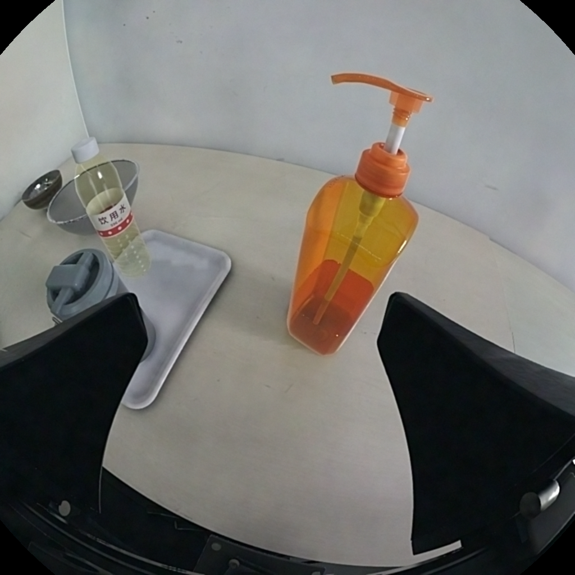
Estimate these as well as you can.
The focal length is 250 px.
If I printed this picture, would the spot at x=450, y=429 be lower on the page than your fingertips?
Yes.
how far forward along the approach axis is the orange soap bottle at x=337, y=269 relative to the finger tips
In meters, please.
Roughly 0.099 meters ahead of the tips.
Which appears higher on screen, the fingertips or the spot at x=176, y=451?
The fingertips are higher in the picture.
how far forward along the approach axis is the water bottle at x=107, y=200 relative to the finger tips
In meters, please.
Roughly 0.181 meters ahead of the tips.
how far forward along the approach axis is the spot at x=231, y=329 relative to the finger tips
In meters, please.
Roughly 0.192 meters ahead of the tips.
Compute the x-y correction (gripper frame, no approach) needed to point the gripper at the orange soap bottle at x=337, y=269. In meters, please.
Move 0.047 meters to the right and 0.026 meters down.
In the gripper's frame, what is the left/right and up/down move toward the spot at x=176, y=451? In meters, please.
To line the gripper up with the spot at x=176, y=451 in its own frame, it should move 0.115 meters to the left and 0.222 meters down.
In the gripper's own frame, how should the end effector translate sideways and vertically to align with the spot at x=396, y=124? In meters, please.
Aligning the claw with the spot at x=396, y=124 in the gripper's frame takes 0.076 meters to the right and 0.077 meters up.
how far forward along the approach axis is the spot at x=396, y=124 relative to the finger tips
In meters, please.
Roughly 0.084 meters ahead of the tips.
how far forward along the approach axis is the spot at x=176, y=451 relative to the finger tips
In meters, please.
Roughly 0.046 meters ahead of the tips.
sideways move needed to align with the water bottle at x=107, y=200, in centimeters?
It's 19.6 centimeters to the left.
